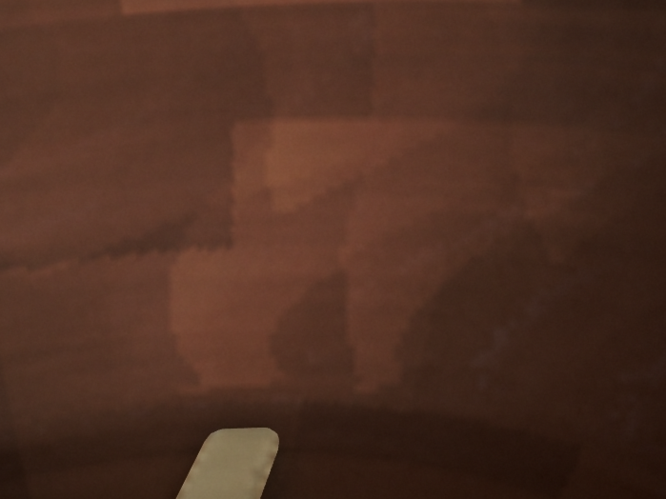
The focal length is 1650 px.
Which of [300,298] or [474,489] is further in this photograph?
[300,298]

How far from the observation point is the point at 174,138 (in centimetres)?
25.5

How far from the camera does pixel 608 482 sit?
21.2cm

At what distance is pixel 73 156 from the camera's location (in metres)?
0.25

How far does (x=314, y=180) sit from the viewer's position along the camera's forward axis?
0.824 ft

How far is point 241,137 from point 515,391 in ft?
0.20

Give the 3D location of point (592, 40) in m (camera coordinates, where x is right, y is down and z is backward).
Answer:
(0.037, -0.030, -0.238)

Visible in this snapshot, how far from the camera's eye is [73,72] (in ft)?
0.84

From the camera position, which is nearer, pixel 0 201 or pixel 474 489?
pixel 474 489

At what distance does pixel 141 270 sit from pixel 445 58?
0.06 meters

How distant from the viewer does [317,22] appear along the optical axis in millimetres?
253

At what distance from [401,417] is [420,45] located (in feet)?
0.19

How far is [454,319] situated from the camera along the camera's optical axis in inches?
9.29

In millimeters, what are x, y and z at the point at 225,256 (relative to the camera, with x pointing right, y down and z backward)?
(-16, 1, -249)

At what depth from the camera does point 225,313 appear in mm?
245

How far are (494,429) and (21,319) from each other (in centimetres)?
7.2

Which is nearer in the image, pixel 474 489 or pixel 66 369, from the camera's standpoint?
pixel 474 489

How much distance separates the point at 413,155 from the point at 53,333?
0.06m

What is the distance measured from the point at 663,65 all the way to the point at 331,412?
6.8cm

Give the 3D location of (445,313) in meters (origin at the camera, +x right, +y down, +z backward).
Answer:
(0.016, 0.009, -0.237)

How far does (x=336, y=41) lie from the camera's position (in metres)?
0.25
